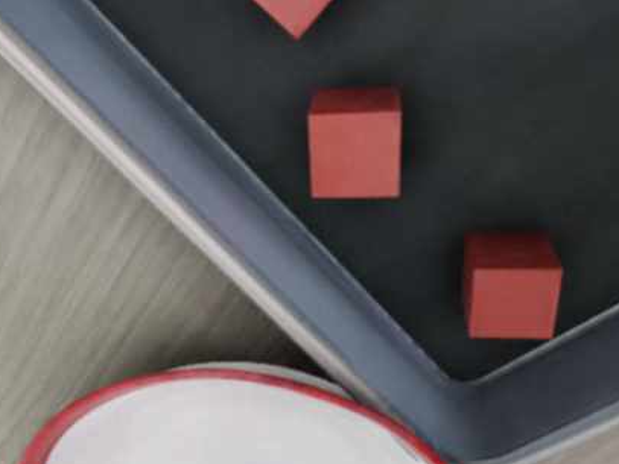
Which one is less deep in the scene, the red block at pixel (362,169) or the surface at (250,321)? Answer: the red block at pixel (362,169)
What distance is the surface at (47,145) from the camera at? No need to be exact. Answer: approx. 18 cm
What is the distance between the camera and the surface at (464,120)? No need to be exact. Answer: approx. 16 cm
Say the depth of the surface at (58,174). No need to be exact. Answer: approx. 18 cm
